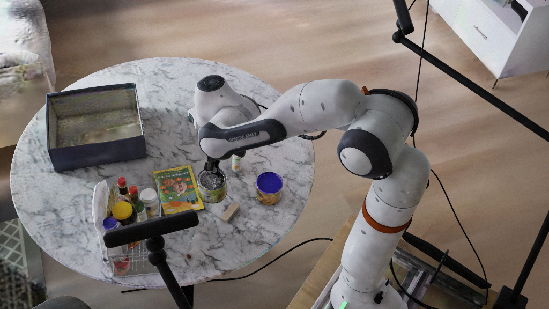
Operator: What depth would a depth sensor at the camera report for the open green can at 213,184?
Robot: Approx. 5.2 feet
Operator: For this image, determine the depth of the wooden block at 227,214.
Robot: Approx. 5.8 feet
Operator: The spot at pixel 180,216 vs the spot at pixel 157,213, which is nearer the lens?
Robot: The spot at pixel 180,216
Operator: Work out how far the spot at pixel 158,151 is from the camera's viewpoint.
Robot: Approx. 6.4 feet
Operator: How much distance separates the camera from the spot at pixel 324,278?
Robot: Approx. 5.5 feet
Operator: Which has the larger distance to the camera, the purple lidded container at 271,184 or the spot at pixel 378,170?
Robot: The purple lidded container at 271,184
Operator: How far is the purple lidded container at 271,184 from the spot at pixel 143,157?
Robot: Approx. 1.5 feet
